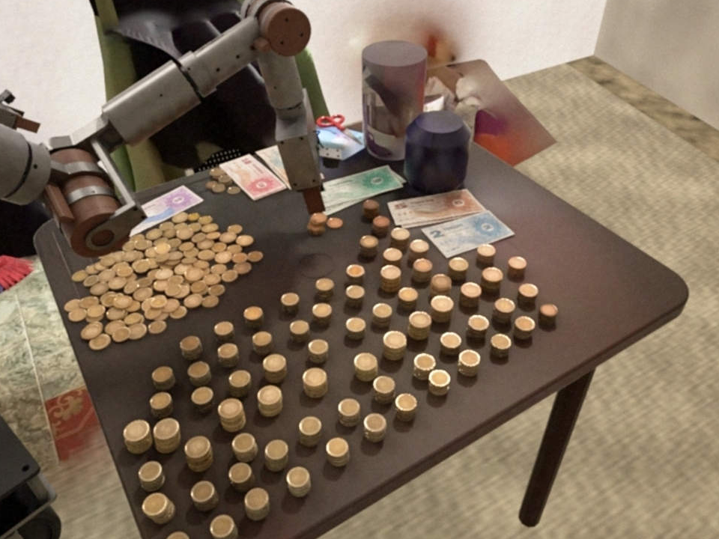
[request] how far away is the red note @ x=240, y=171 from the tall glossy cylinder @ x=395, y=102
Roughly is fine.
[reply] Approx. 12 inches
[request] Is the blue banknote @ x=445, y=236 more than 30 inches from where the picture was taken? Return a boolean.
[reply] True
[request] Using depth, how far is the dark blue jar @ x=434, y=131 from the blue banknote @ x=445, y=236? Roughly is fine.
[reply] Approx. 7 inches
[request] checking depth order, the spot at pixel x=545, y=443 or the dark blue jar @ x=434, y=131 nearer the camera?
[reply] The dark blue jar @ x=434, y=131
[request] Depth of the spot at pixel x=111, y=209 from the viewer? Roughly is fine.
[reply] Approx. 26 inches
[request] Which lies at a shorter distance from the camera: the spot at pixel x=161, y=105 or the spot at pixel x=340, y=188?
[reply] The spot at pixel x=161, y=105
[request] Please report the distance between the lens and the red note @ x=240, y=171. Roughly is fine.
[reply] Approx. 45 inches
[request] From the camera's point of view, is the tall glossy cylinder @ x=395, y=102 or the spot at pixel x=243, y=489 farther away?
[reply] The tall glossy cylinder @ x=395, y=102
